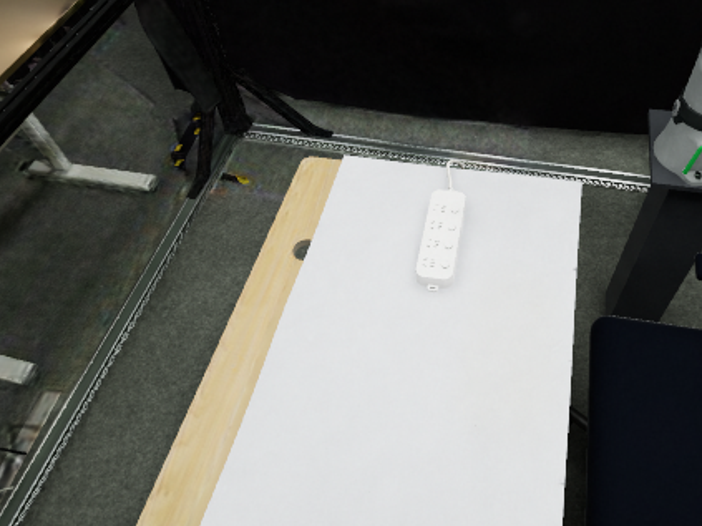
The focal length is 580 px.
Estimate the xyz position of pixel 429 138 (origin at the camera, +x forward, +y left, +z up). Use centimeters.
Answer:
(221.3, -30.6, 48.3)

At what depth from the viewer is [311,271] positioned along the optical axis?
1.09 metres

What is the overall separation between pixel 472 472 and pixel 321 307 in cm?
38.0

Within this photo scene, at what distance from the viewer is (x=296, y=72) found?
2280 millimetres

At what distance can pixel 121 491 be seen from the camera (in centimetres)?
159.7

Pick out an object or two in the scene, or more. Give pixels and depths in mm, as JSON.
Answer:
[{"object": "white power strip", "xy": [440, 264], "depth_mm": 1022}]

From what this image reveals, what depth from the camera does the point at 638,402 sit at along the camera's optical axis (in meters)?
1.08

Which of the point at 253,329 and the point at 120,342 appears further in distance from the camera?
the point at 120,342

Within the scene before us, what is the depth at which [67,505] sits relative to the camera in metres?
1.60

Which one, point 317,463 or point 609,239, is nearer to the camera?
point 317,463

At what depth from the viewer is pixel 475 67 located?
6.589 ft

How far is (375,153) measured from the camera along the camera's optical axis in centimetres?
215.7

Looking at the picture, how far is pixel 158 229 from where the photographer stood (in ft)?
6.94

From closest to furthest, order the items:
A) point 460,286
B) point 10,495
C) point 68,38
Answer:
point 460,286
point 68,38
point 10,495

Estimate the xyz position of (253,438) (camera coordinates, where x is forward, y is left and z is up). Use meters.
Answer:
(0.918, 0.148, -0.272)

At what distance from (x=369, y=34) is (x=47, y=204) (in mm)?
1339

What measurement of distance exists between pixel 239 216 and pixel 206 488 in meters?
1.31

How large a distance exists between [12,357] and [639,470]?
70.25 inches
